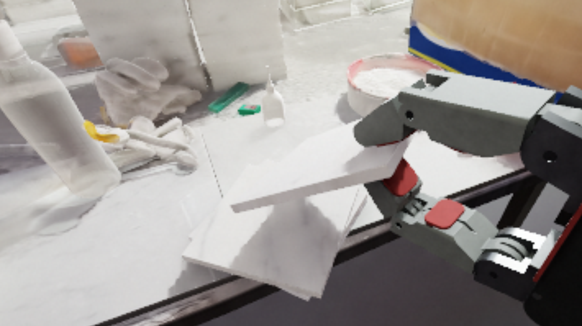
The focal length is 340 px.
Please compare the white tile located at (338, 153) and the translucent plastic bottle located at (71, 148) and say which is nearer to the camera.
Answer: The white tile.
Before I do anything, I need to know how wide the translucent plastic bottle located at (71, 148) is. (Unit: cm)
Answer: 6.5 cm.
How far apart, point to point, are the white tile located at (338, 153) and the translucent plastic bottle located at (71, 148)? (Unit: cm)
Answer: 32.5 cm.
